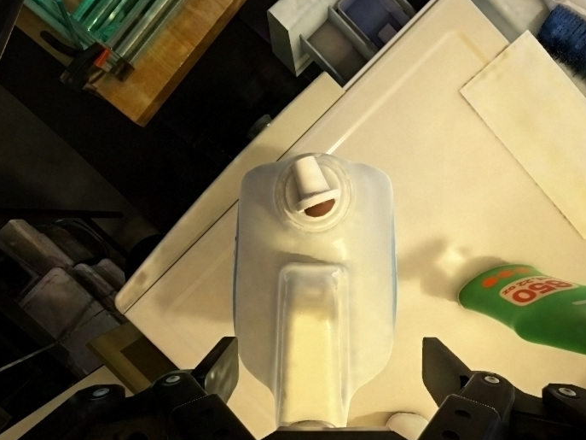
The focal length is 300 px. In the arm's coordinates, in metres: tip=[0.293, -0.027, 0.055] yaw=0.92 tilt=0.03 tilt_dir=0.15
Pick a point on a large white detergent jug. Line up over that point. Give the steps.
Large white detergent jug: at (296, 348)
Going straight down, the gripper lands at: (327, 322)
Error right in the image ≈ -0.019 m
Error up in the image ≈ -0.016 m
Image right, in the arm's axes = (cos(yaw), sin(yaw)) = (cos(0.92), sin(0.92)) = (0.606, 0.796)
Image up, in the arm's axes = (-sin(yaw), cos(yaw)) = (-0.796, 0.606)
Move = error right × image right + error up × image up = -0.019 × (0.606, 0.796) + (-0.016) × (-0.796, 0.606) = (0.001, -0.025) m
Target = tip + move = (0.293, -0.027) + (0.001, -0.025) = (0.294, -0.052) m
Length of the move = √(0.001² + (-0.025)²) = 0.025 m
Lined up to begin with (within 0.02 m)? 0.025 ≥ 0.02, so no
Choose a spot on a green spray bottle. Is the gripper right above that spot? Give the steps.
Green spray bottle: at (568, 310)
Going straight down, the gripper lands at: (327, 322)
Error right in the image ≈ 0.242 m
Error up in the image ≈ -0.029 m (measured parallel to the ground, though from here the point appears above the landing spot)
Image right, in the arm's axes = (cos(yaw), sin(yaw)) = (cos(0.92), sin(0.92)) = (0.606, 0.796)
Image up, in the arm's axes = (-sin(yaw), cos(yaw)) = (-0.796, 0.606)
Move = error right × image right + error up × image up = 0.242 × (0.606, 0.796) + (-0.029) × (-0.796, 0.606) = (0.170, 0.175) m
Target = tip + move = (0.293, -0.027) + (0.170, 0.175) = (0.463, 0.148) m
Length of the move = √(0.170² + 0.175²) = 0.244 m
Lined up (within 0.02 m)? 0.244 ≥ 0.02, so no
